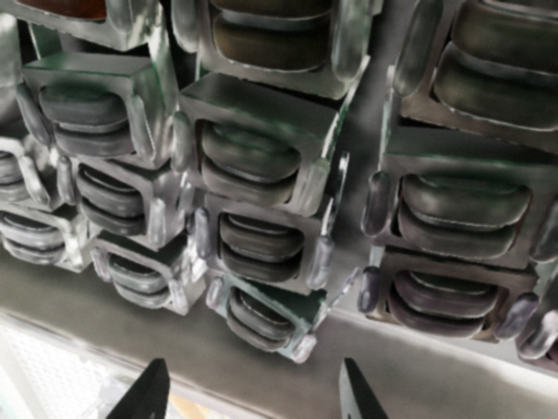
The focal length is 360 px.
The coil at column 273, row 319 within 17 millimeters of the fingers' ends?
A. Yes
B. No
B
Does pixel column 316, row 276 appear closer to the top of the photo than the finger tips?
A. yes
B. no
A
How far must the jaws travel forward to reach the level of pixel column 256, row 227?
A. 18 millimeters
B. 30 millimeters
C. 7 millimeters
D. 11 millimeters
B
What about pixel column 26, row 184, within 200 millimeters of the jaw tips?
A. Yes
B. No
A
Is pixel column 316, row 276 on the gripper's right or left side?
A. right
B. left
A
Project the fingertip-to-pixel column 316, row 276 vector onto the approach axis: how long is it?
23 millimeters
